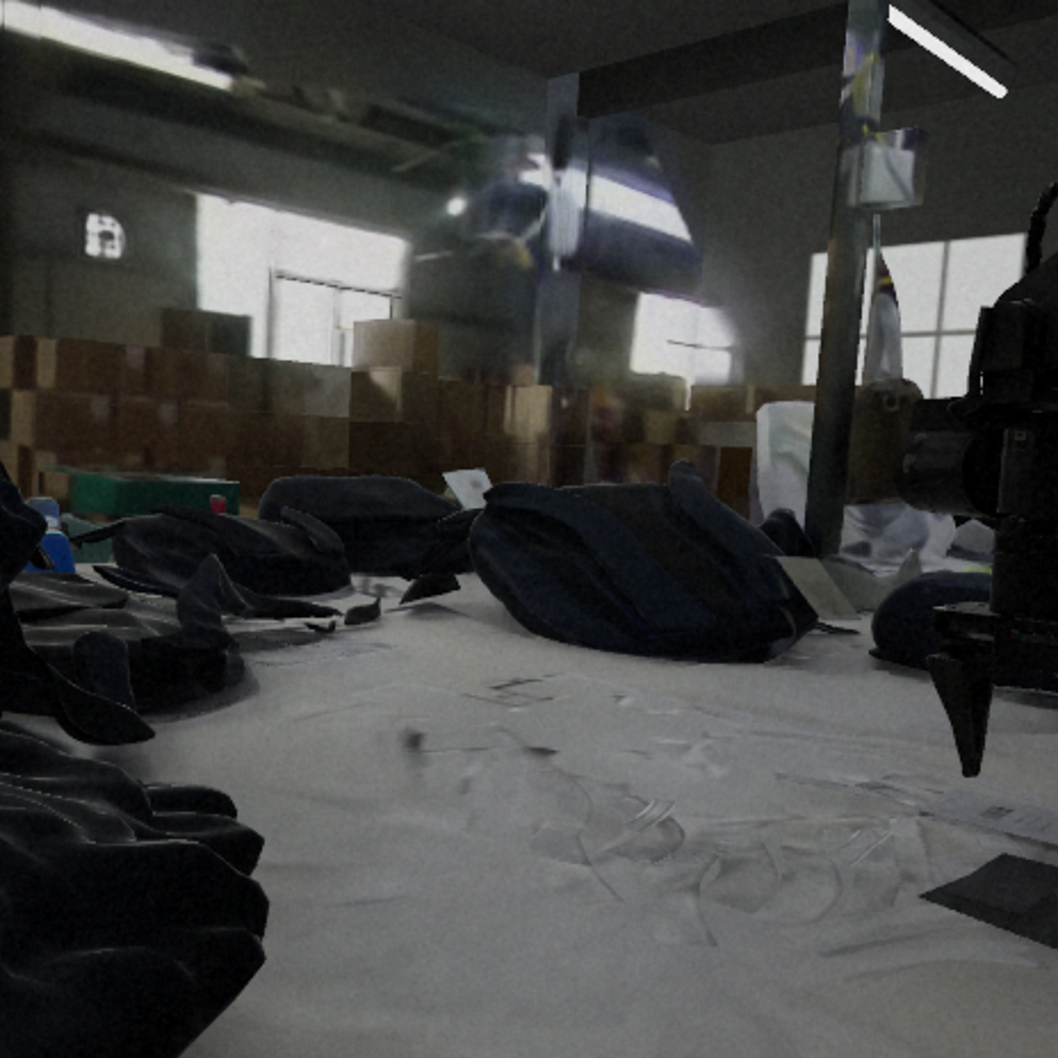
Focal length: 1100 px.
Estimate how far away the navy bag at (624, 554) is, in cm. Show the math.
Actual size ≈ 45.7 cm
Opposite edges: (449, 535), (786, 572)
Size in pixels = sqrt((786 - 449)^2 + (572 - 535)^2) = 339 px
Depth = focal length * actual size / size in pixels = 1100 * 45.7 / 339 = 148.3 cm
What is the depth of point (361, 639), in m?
1.27
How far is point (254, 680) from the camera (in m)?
1.04
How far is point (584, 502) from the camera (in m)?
1.45
